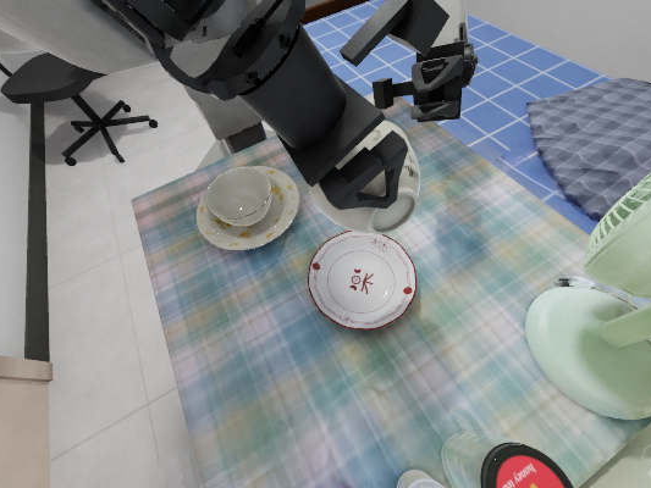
**Question:** Compute the depth of the bowl near (226, 200) in camera coordinates. In cm, please. A rough figure will do.
**Answer:** It's 57 cm away.

**Question:** nearer the camera? the clear jar near (464, 470) or the light green desk fan near (572, 338)
**Answer:** The clear jar, by the look of it.

**Question:** Would you say the white plate near (349, 283) lies more than 81 cm from where the camera is?
**Answer:** No

